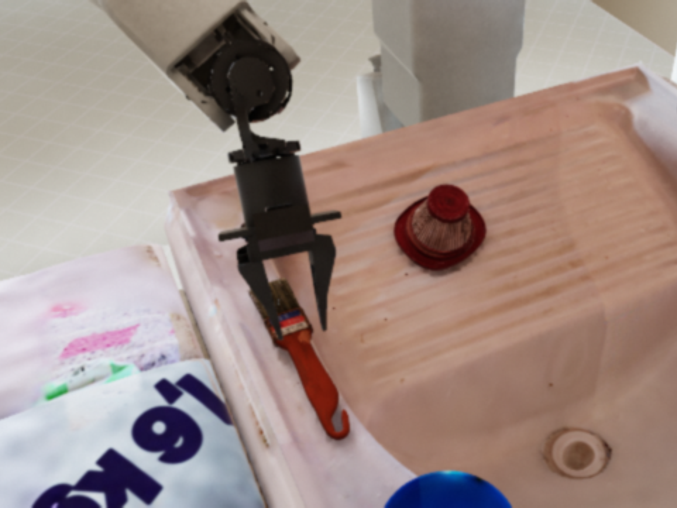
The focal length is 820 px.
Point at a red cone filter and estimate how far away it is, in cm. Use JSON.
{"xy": [454, 227], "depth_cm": 91.0}
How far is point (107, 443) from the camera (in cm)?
68.3
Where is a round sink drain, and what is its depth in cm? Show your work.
Position in the image: (573, 449)
Endpoints: (541, 452), (607, 452)
Apparent size = 607 - 541 = 66 px
Real size: about 7.7 cm
Depth = focal length * real size / apparent size = 820 * 7.7 / 66 = 95.7 cm
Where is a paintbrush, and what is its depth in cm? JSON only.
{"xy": [320, 392], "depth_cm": 70.4}
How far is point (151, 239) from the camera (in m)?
2.188
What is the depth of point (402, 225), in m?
0.948
